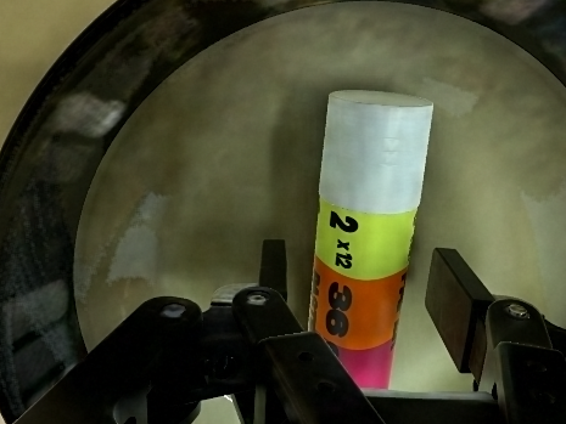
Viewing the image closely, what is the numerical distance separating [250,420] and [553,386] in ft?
0.202

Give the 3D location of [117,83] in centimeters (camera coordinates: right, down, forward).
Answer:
(-4.0, -3.1, 12.7)

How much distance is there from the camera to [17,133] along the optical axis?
0.117 meters

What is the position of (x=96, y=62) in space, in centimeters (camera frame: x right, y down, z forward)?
(-4.1, -3.3, 11.7)

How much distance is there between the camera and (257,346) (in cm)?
10.2

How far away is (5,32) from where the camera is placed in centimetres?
16.8

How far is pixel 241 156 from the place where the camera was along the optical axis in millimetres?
168

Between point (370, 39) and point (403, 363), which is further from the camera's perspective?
point (403, 363)

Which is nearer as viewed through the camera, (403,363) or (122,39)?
(122,39)

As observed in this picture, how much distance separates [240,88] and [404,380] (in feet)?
0.405

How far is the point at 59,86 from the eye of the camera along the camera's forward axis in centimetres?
11.5

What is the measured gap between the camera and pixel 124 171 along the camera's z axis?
15.2 centimetres

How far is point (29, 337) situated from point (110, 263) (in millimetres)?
30

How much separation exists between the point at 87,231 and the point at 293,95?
0.238 feet

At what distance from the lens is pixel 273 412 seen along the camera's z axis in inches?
3.88

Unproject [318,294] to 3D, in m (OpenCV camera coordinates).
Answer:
(0.011, 0.025, 0.160)

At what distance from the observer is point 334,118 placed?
0.141 meters

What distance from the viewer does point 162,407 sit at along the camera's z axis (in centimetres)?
11.8

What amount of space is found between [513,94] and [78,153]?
4.76 inches

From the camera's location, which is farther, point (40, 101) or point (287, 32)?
point (287, 32)

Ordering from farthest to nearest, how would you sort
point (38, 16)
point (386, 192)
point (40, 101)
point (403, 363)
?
point (403, 363)
point (38, 16)
point (386, 192)
point (40, 101)

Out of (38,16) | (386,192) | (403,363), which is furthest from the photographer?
(403,363)

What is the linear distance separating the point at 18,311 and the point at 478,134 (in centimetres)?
14.3
